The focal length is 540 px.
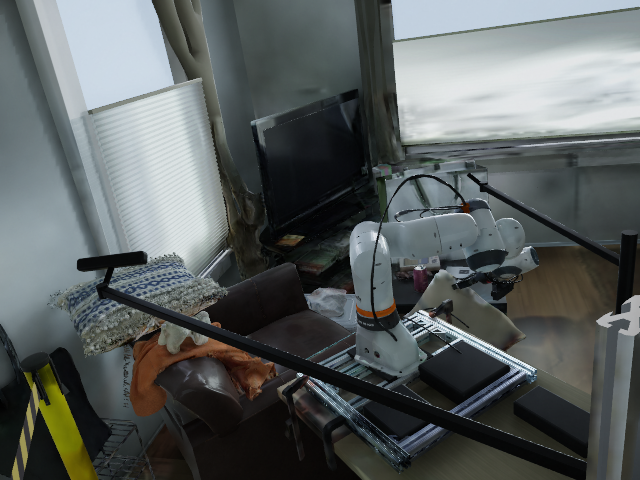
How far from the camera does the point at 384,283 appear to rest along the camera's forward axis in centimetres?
149.4

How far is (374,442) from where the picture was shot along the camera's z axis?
4.289 ft

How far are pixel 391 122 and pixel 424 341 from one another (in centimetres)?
227.1

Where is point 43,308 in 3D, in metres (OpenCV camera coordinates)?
(-1.010, 0.250, 1.970)

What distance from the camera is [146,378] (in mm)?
1618

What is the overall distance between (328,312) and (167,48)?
63.81 inches

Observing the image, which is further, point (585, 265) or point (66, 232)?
point (585, 265)

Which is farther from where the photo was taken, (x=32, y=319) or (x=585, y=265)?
(x=585, y=265)

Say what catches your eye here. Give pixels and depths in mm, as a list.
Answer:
- orange blanket (154, 354): 1654 mm
- barrier post (51, 386): 1399 mm
- wire basket (134, 458): 2152 mm

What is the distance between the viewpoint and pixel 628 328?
1.661ft

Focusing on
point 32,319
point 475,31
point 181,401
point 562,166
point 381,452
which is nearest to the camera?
point 381,452

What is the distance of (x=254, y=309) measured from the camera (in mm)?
2460

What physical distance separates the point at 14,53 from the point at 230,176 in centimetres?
138.0

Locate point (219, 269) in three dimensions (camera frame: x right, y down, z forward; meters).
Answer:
(-0.618, 0.181, 3.314)

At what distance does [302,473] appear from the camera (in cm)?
186.8

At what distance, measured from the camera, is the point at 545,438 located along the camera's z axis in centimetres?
129.0

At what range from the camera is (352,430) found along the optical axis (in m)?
1.391

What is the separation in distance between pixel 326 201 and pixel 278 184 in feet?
1.698
